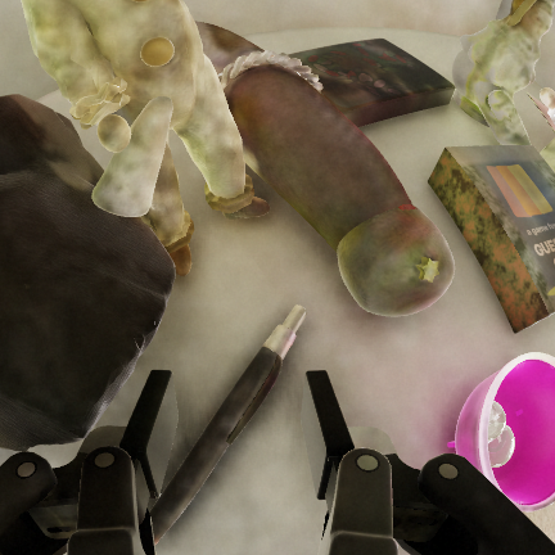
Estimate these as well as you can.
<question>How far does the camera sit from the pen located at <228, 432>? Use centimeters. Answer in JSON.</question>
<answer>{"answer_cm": 11.0}</answer>
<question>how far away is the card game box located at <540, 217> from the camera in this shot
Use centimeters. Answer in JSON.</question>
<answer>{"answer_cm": 13.8}</answer>
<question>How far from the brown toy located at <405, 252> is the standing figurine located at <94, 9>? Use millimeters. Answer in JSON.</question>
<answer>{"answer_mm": 115}</answer>
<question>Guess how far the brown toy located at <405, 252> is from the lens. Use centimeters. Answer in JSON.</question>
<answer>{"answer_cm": 10.8}</answer>
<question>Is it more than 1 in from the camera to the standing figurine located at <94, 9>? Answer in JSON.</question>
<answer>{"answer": true}</answer>
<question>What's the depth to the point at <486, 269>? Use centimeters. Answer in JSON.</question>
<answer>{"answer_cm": 15.1}</answer>
